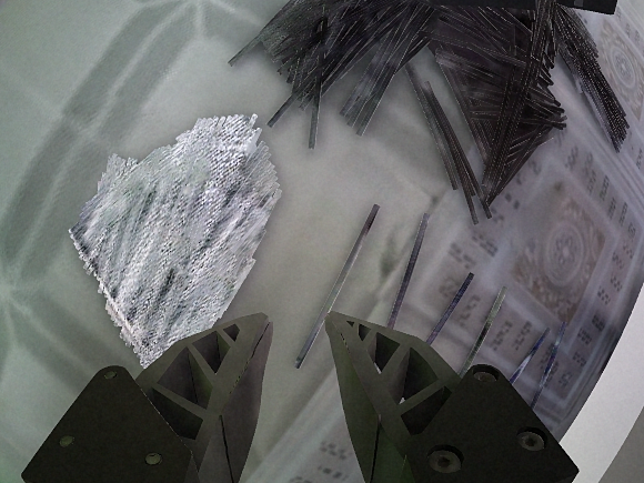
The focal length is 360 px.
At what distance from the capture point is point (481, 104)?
22.9 centimetres

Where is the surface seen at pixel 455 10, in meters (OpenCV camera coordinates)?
(0.098, -0.166, 0.207)

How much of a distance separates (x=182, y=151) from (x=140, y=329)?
4.55 inches

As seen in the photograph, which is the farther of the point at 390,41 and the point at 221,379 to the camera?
the point at 390,41

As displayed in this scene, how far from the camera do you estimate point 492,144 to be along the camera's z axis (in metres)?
0.23

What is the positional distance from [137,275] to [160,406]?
15.5 cm

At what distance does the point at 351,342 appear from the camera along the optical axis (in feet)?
0.30

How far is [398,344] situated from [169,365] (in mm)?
57

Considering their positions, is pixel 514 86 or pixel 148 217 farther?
pixel 514 86

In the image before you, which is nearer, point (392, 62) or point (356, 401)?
point (356, 401)

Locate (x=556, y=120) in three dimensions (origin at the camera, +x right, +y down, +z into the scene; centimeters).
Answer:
(19.8, -10.0, 24.1)

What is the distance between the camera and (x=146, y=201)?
0.652 ft

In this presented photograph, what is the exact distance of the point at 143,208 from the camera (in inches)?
7.82

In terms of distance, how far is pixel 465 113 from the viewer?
0.747 feet

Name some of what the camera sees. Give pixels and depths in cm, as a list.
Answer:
- rod [338,283]: 22.0 cm

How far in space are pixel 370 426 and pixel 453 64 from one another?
0.784 ft

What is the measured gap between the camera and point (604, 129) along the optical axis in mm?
252

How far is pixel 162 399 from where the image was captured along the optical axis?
6.4 cm
